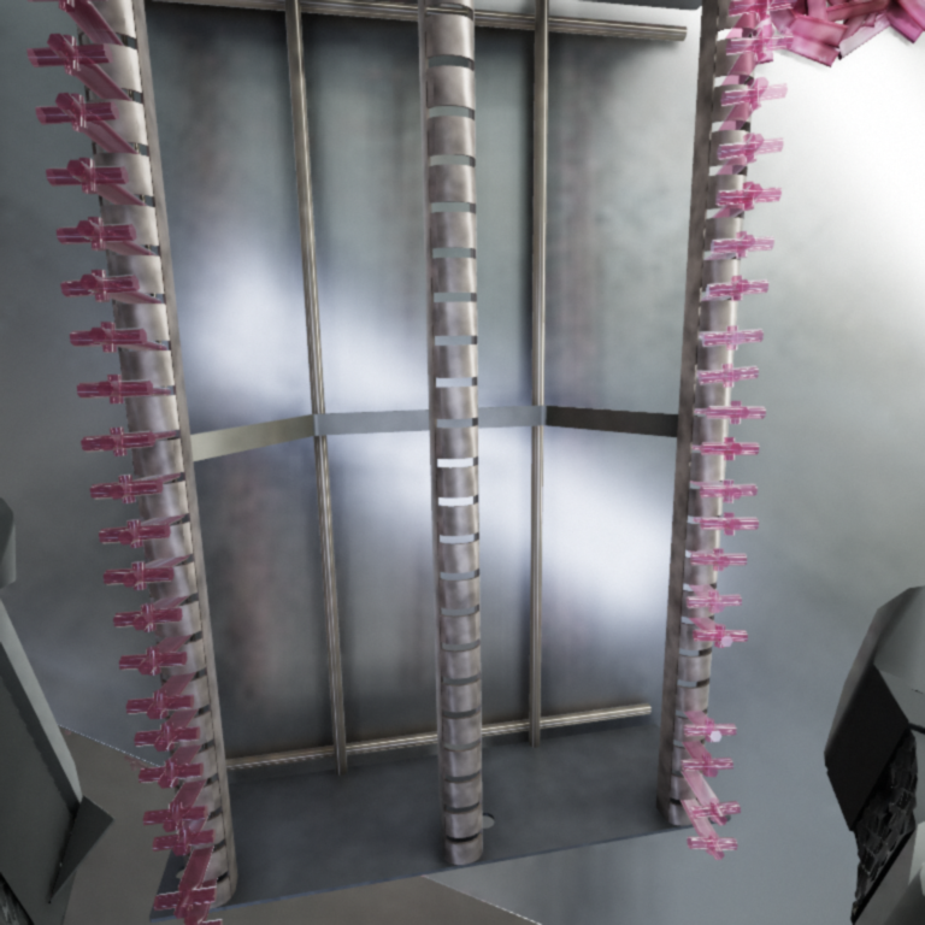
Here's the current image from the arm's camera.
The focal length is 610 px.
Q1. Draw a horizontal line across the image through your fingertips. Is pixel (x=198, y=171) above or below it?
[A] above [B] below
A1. [A]

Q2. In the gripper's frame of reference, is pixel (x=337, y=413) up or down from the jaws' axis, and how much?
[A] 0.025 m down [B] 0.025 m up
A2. [A]

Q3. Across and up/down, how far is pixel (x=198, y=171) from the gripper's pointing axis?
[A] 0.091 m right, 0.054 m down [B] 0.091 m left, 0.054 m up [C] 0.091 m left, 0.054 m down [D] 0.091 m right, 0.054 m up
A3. [B]

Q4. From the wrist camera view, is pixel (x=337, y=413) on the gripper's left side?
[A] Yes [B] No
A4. [A]

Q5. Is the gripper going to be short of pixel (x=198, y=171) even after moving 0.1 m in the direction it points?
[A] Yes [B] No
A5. [A]

